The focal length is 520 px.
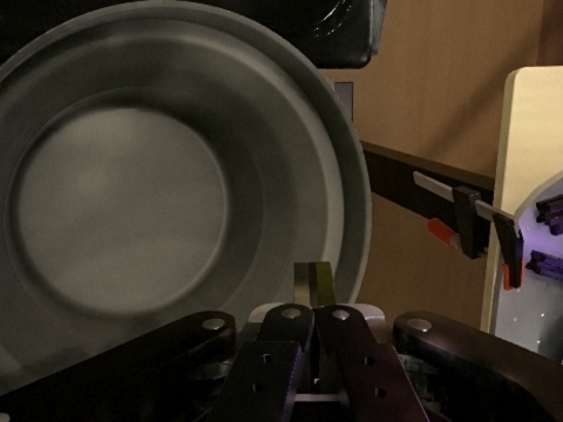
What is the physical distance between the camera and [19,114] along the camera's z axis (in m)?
0.24

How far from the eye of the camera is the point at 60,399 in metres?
0.10

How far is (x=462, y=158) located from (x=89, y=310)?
4.436 feet

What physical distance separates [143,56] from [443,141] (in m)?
1.32

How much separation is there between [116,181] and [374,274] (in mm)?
1252

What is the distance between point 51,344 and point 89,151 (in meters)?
0.12

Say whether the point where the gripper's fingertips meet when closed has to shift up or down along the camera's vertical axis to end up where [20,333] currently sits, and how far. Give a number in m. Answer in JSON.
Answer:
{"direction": "down", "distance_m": 0.032}

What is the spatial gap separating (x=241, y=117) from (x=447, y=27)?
4.082 feet

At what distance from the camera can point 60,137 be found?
0.32 meters

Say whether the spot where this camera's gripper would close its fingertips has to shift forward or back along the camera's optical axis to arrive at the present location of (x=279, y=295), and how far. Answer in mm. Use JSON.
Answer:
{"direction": "forward", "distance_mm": 159}

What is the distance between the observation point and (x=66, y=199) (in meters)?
0.33

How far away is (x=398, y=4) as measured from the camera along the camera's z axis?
133.8 cm

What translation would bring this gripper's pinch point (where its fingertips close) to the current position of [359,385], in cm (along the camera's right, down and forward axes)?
(0.3, 0.4, -8.4)

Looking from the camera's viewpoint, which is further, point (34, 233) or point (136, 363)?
point (34, 233)

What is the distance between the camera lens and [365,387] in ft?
0.30

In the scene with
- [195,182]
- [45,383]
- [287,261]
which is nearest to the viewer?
[45,383]

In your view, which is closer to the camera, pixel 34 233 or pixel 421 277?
pixel 34 233

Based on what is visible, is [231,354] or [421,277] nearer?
[231,354]

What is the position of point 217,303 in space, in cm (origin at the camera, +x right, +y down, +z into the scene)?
(-4.3, 6.2, 35.4)

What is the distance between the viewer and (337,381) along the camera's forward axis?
3.93 inches

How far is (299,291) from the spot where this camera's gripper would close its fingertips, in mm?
30

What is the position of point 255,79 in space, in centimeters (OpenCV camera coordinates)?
(-1.5, -7.4, 29.5)

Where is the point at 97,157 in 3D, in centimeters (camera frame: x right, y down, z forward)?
(-11.6, -3.4, 33.6)

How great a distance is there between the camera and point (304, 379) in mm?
112

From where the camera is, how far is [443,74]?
1.42 metres

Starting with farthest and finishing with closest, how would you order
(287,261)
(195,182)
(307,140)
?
(195,182) → (287,261) → (307,140)

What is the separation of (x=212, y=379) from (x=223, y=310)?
0.23 m
